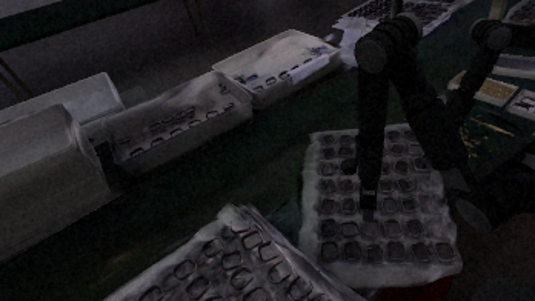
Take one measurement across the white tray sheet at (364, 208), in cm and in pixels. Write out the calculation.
Actual size ≈ 39.7 cm
Endpoints: (301, 215), (448, 200)
Apparent size = √((448 - 301)² + (215 - 200)²) = 148 px
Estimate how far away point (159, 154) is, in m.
1.03
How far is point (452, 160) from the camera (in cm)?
45.1
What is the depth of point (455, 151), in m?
0.45
